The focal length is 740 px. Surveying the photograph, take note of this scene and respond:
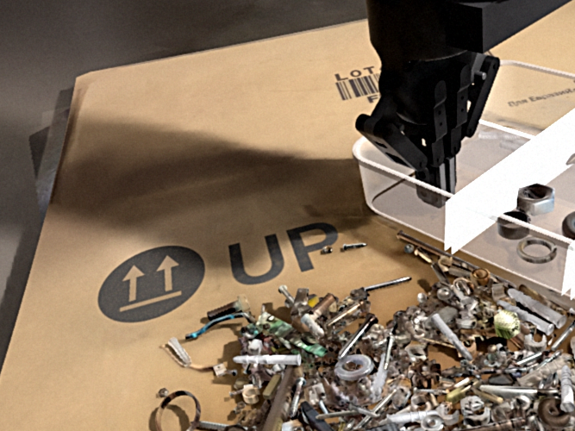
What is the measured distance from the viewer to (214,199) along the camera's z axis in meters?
0.62

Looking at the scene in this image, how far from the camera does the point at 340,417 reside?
39.7 cm

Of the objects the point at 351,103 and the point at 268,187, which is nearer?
the point at 268,187

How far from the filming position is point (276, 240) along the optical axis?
0.55 m

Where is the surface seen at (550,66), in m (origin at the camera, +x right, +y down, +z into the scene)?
(0.259, -0.147, 0.720)

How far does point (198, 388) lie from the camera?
1.454 ft

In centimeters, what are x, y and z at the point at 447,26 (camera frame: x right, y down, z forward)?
(8.8, -10.3, 40.2)

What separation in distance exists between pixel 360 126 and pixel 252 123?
0.27 metres

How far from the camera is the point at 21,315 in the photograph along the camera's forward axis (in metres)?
0.53

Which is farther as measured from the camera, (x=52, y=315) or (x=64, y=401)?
(x=52, y=315)

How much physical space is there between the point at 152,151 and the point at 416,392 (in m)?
0.39

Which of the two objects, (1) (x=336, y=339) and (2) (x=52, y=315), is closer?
(1) (x=336, y=339)

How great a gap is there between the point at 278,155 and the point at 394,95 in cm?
21.1

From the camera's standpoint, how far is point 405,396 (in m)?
0.41

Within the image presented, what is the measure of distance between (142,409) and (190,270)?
0.13 meters

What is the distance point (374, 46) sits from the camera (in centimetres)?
47.1

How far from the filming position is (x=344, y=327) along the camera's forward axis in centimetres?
46.4
